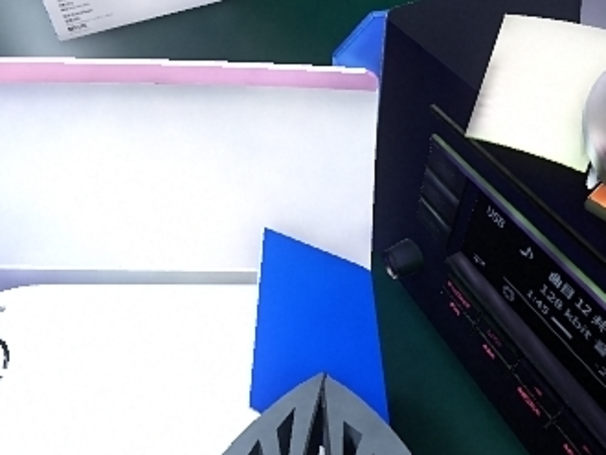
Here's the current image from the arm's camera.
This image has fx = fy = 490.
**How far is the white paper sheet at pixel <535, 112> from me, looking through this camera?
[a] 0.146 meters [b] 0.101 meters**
a

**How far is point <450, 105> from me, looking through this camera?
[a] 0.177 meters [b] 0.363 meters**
a

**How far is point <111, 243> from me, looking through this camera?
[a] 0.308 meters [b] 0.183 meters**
b

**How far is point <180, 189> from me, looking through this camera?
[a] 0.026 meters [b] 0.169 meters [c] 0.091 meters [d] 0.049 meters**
b

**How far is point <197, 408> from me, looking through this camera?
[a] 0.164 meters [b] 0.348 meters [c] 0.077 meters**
a

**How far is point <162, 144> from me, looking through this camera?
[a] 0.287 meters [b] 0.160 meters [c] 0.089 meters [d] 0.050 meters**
b

